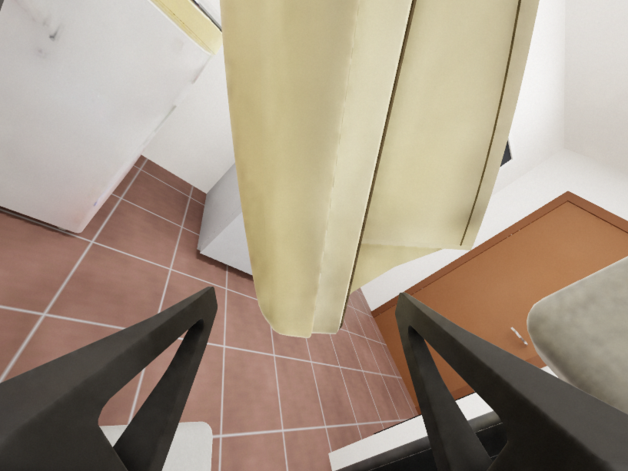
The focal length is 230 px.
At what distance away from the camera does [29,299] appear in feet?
2.118

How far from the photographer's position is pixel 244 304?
128.6cm

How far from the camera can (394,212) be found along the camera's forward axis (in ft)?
0.258

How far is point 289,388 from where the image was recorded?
3.892 ft

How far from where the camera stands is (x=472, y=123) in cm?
6.5

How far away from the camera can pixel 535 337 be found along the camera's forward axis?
144 millimetres

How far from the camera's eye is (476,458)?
0.264 ft

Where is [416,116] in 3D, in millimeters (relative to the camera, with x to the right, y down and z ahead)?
(28, -33, 64)

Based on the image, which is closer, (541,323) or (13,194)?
(541,323)

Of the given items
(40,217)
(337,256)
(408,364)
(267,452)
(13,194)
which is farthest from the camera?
(267,452)

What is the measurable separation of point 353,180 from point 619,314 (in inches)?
6.08

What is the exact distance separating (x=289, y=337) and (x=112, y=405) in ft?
2.827

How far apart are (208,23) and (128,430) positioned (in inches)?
29.71

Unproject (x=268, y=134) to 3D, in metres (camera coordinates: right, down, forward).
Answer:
(-0.012, -0.026, 0.059)

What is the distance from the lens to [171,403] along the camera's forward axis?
0.278 ft

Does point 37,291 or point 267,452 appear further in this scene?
point 267,452

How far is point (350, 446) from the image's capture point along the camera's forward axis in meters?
1.097

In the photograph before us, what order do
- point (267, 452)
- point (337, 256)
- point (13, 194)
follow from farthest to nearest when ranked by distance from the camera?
1. point (267, 452)
2. point (13, 194)
3. point (337, 256)

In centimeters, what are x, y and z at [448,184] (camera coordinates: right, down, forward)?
(4.2, -1.7, 7.4)

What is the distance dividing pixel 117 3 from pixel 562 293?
85.4cm

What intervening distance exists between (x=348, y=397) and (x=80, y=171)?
1712 mm

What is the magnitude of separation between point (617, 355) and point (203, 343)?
18.8 cm

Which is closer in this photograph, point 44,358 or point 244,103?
point 244,103
